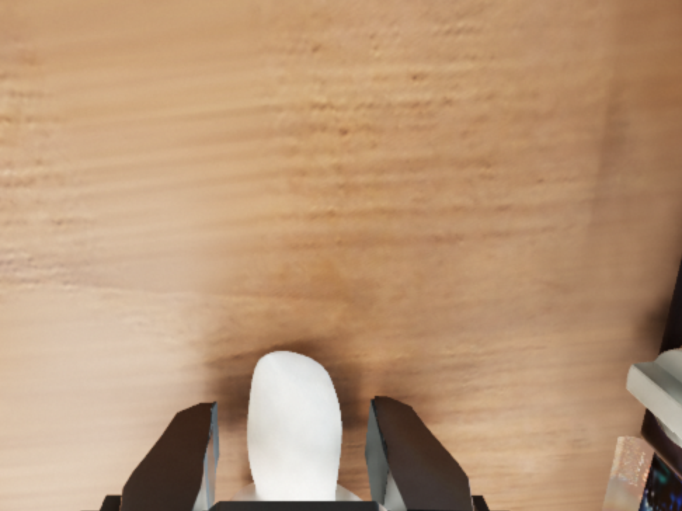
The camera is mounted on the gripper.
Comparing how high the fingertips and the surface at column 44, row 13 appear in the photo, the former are lower.
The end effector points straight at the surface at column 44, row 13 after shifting 57 mm left and 110 mm up.
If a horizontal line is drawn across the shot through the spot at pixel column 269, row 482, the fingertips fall above it.
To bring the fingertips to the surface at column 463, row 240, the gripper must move 47 mm right, 57 mm up and 10 mm forward.
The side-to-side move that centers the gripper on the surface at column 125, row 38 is 39 mm left.
